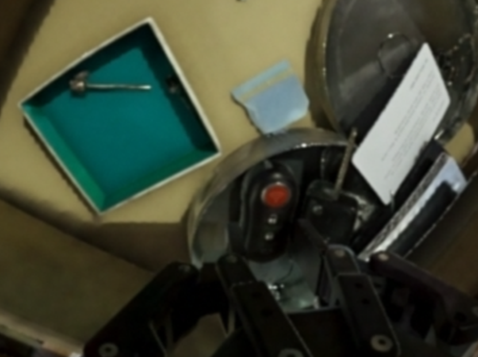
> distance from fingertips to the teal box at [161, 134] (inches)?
3.0 in
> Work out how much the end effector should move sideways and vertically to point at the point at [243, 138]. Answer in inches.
left by 0.5 in / up by 2.0 in
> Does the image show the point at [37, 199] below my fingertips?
no
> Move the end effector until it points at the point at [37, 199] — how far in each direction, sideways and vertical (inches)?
left by 5.2 in / up by 0.7 in
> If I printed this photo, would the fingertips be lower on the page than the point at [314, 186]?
yes
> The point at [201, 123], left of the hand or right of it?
left
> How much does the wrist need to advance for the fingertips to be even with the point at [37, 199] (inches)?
0.4 in
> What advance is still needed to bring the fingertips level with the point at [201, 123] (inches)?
0.2 in
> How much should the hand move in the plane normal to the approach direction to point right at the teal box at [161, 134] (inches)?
left by 2.1 in / up by 2.1 in
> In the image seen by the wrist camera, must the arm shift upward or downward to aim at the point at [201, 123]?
up
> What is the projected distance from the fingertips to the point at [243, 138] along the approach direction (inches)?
0.6 in
